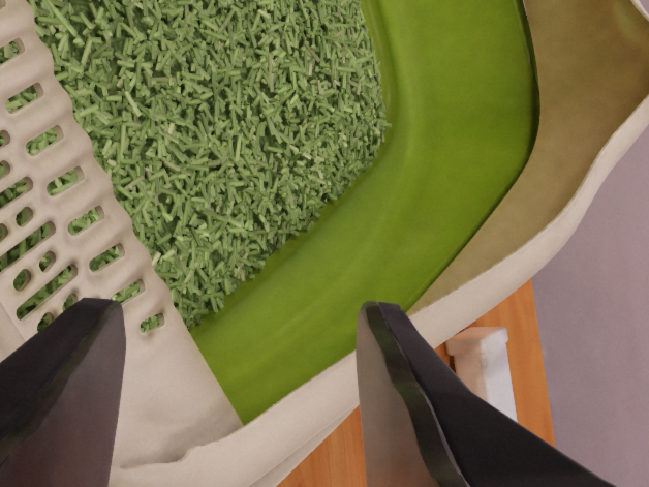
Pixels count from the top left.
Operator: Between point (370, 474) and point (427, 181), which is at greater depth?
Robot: point (427, 181)
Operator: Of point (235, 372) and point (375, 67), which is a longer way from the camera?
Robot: point (375, 67)
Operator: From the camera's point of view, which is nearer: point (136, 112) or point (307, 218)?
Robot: point (136, 112)
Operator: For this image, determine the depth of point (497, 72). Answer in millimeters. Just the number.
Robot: 521
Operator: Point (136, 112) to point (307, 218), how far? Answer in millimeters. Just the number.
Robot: 116
